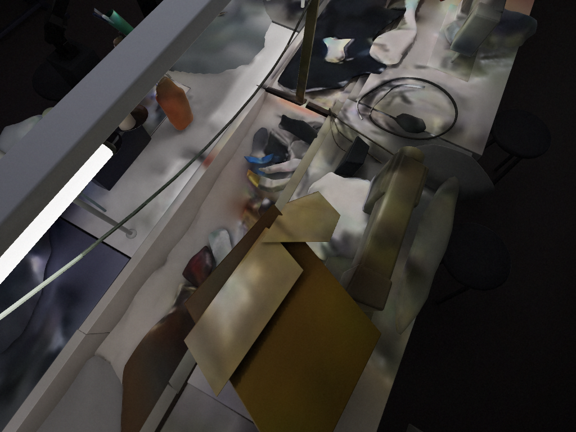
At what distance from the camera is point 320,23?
133.9cm

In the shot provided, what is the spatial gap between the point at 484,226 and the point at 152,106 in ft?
5.042

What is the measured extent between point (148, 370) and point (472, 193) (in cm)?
122.6

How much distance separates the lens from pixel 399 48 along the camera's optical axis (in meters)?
1.224

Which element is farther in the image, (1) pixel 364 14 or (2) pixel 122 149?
(1) pixel 364 14

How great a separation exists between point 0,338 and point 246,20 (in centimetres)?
143.1

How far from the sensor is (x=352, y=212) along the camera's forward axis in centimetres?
96.6

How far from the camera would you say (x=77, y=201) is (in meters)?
0.703

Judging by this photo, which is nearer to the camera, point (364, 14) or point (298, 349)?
point (298, 349)

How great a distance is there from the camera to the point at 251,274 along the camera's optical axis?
2.067ft

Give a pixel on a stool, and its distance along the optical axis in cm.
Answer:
(517, 126), 151.8 cm

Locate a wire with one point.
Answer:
(95, 243)

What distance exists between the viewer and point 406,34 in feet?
4.166

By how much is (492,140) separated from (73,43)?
2.104 metres

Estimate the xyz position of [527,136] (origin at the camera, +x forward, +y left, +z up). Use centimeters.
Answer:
(149.7, -124.8, 41.1)

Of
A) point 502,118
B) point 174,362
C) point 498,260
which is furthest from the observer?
point 502,118

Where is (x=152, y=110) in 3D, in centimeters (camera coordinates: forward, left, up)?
(115.5, 54.3, 42.3)

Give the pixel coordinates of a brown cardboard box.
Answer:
(265, 323)

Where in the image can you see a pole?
(311, 32)

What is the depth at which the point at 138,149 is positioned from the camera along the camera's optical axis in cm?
105.9

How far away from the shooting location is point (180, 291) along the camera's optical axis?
1003 millimetres
